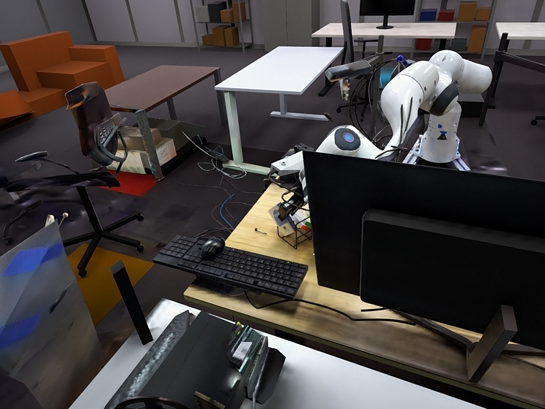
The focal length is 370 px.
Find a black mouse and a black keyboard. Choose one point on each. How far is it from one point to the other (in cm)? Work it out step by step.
Black mouse: pixel (209, 253), depth: about 103.3 cm
Black keyboard: pixel (283, 280), depth: about 95.6 cm
Difference across the image: about 21.3 cm
Depth difference = 103.3 - 95.6 = 7.7 cm
Total distance = sqrt(difference across the image^2 + depth difference^2) = sqrt(21.3^2 + 7.7^2) = 22.6 cm
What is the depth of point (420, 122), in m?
2.01
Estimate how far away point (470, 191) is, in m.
0.56
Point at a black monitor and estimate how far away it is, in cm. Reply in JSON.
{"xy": [361, 219], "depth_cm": 70.2}
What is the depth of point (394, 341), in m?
0.87
